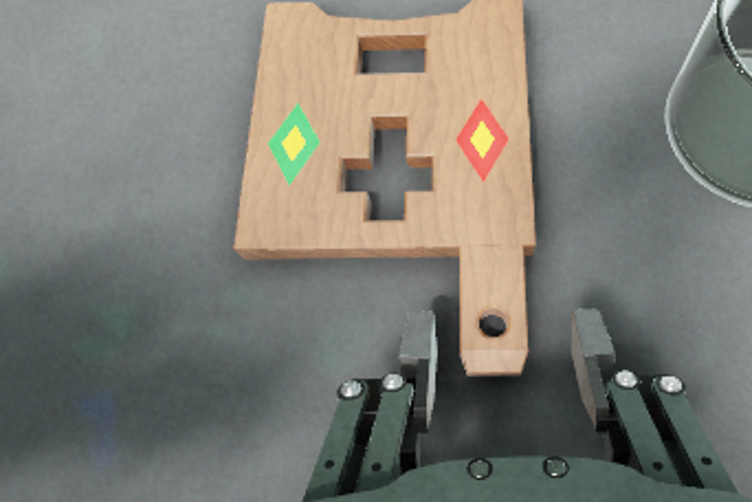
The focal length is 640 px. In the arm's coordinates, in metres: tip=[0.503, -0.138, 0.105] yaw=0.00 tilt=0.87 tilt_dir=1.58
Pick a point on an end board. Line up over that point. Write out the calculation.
End board: at (302, 172)
Where the gripper would land: (502, 342)
Error right in the image ≈ -0.065 m
Error up in the image ≈ 0.056 m
Image right, in the arm's axes = (cos(yaw), sin(yaw)) = (cos(0.00), sin(0.00)) = (1.000, 0.000)
Image up, in the arm's axes = (-sin(yaw), cos(yaw)) = (0.000, 1.000)
Move = error right · image right + error up · image up = -0.065 · (1.000, 0.000) + 0.056 · (0.000, 1.000) = (-0.065, 0.056) m
New position = tip + move = (0.503, -0.138) + (-0.065, 0.056) = (0.438, -0.082) m
Distance to move = √((-0.065)² + 0.056²) = 0.086 m
Lined up before moving (within 0.02 m)? 0.086 ≥ 0.02, so no
